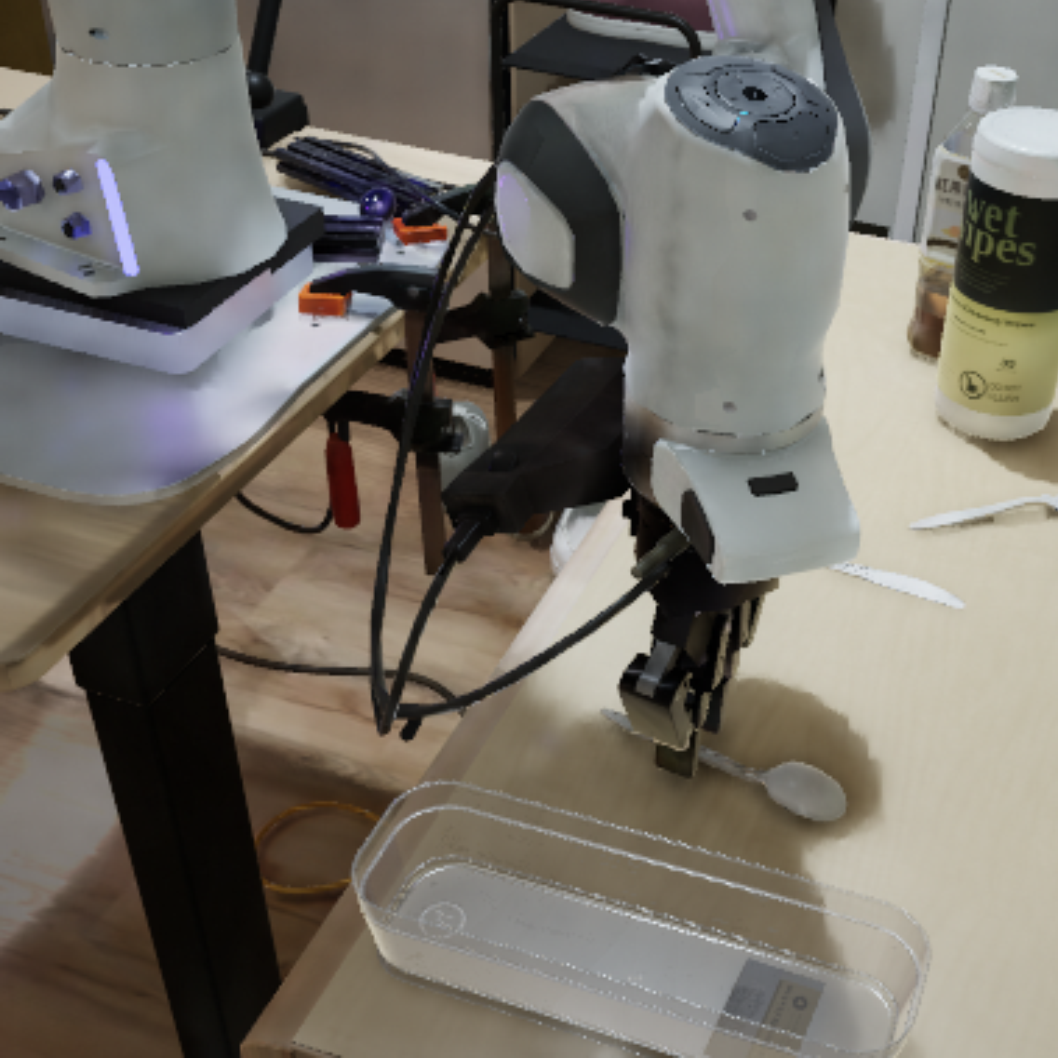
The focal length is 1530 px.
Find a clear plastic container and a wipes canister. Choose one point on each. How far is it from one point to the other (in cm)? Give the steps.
Clear plastic container: at (604, 917), depth ≈ 71.6 cm
Wipes canister: at (1009, 358), depth ≈ 103.6 cm
Gap across the image ≈ 38.8 cm
Depth gap = 103.6 − 71.6 = 32.0 cm
Distance = √(gap across the image² + depth gap²) = √(38.8² + 32.0²) = 50.3 cm
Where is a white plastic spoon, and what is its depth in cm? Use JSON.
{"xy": [799, 785], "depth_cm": 78.1}
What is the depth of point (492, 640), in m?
2.028
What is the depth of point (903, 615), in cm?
91.7
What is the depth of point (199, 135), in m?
0.962
